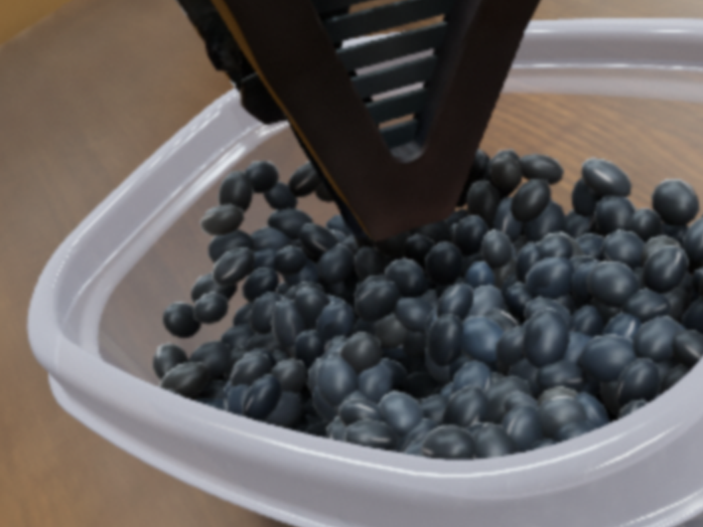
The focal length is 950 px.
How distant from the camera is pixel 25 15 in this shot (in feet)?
2.285

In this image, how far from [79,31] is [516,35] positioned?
54.9cm

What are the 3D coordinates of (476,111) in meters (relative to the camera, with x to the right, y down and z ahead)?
(0.019, -0.023, 0.146)

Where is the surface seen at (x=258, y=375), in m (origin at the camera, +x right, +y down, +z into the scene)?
(-0.020, 0.024, 0.204)

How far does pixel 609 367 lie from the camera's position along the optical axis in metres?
0.169

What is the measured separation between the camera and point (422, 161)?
5.84 inches

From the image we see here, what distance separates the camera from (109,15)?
637mm

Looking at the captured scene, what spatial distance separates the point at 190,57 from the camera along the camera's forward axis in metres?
0.512

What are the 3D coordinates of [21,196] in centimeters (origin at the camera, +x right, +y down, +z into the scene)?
(-15.7, -3.2, 46.2)

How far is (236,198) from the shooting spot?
0.235 metres

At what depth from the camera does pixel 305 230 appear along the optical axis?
0.239 m

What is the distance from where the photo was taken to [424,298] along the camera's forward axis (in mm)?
213

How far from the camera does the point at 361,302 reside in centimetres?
20.9
